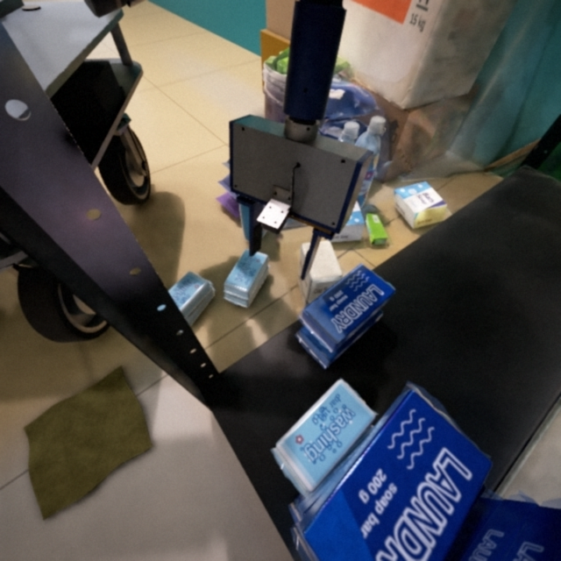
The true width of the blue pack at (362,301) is 6.4 cm.
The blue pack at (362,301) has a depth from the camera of 35.6 cm.
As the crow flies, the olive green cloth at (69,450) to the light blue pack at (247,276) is 36.9 cm.
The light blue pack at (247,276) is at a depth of 50.6 cm.
